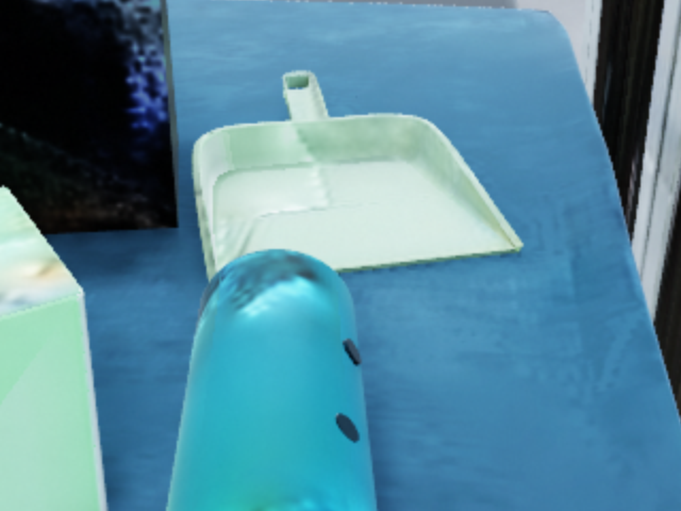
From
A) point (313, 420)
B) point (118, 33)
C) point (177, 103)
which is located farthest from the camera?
point (177, 103)

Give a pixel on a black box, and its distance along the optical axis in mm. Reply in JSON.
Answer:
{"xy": [43, 26], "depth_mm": 333}

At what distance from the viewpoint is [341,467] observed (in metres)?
0.192

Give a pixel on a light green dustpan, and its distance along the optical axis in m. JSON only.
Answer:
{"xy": [418, 209], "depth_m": 0.389}

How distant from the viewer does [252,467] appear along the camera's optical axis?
7.26 inches

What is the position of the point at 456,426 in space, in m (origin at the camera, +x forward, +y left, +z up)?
(0.267, -0.035, -0.051)

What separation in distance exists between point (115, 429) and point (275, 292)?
6.8 centimetres

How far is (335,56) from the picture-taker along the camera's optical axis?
23.30 inches

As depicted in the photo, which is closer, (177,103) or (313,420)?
(313,420)

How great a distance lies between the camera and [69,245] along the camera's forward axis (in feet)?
1.205

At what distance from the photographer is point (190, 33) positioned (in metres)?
0.639

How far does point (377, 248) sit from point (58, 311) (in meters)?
0.175

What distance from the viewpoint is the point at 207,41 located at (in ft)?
2.036

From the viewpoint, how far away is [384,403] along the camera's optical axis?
10.90 inches

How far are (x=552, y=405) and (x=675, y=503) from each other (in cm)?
5.5

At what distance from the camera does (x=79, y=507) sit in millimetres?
229

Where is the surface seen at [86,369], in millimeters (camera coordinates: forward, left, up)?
(213, 59, -27)

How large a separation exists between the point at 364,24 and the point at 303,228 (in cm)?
32.8
